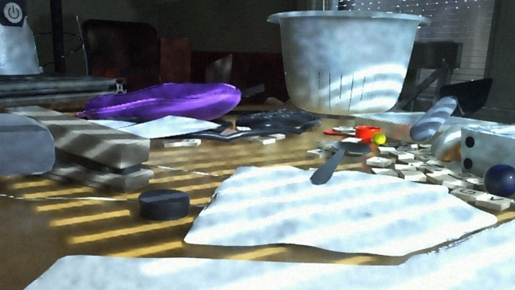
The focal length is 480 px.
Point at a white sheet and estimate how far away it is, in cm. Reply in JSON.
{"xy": [364, 205], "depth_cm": 29.3}
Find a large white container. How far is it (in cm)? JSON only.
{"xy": [379, 39], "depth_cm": 69.9}
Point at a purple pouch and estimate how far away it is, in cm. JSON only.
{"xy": [135, 105], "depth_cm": 58.5}
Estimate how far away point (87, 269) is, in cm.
17.3
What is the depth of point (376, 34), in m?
0.695
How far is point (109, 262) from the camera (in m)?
0.179
